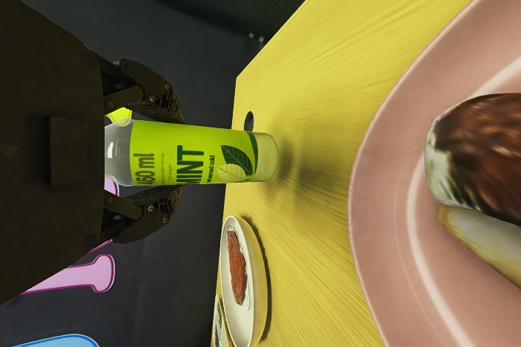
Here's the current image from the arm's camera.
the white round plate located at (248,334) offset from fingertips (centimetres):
right 7.4; down 30.6; forward 8.2
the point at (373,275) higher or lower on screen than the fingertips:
lower
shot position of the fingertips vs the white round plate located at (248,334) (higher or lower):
higher
